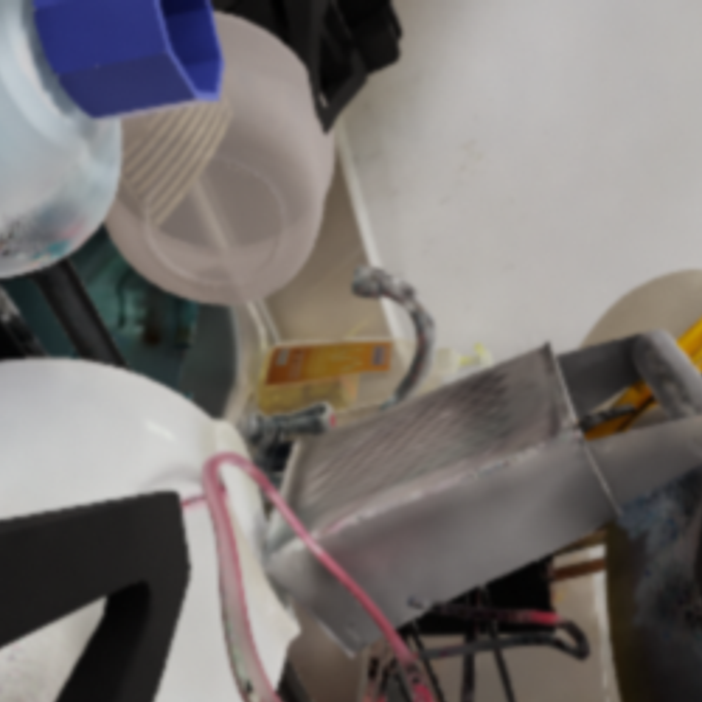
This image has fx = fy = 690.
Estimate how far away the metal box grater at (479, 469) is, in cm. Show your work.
Actual size ~ 14.5 cm
Edge pixels: (320, 547), (694, 365)
Size in pixels = sqrt((694 - 320)**2 + (547 - 365)**2) = 416 px
Depth = focal length * actual size / size in pixels = 690 * 14.5 / 416 = 24.1 cm
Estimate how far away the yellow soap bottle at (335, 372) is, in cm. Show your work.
Actual size ~ 8.6 cm
Edge pixels: (334, 340), (337, 412)
Size in pixels = sqrt((337 - 334)**2 + (412 - 340)**2) = 72 px
Depth = focal length * actual size / size in pixels = 690 * 8.6 / 72 = 82.4 cm
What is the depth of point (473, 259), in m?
0.770
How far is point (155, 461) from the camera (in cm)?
19.3
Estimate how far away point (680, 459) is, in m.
0.229
